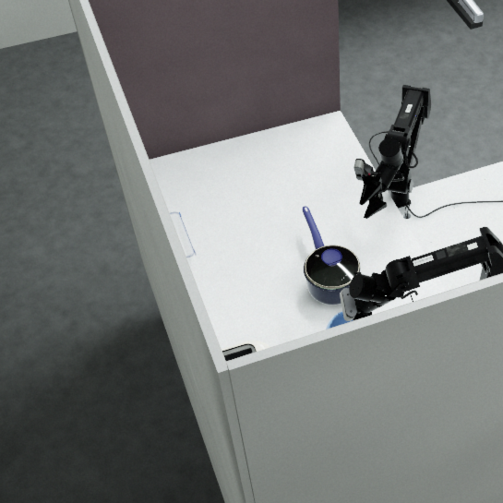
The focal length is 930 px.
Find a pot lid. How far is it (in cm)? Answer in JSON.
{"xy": [329, 264], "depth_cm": 261.4}
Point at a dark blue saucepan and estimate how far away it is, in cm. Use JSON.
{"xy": [329, 294], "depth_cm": 263.3}
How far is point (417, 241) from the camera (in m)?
2.891
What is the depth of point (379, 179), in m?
2.641
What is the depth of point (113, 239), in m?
3.821
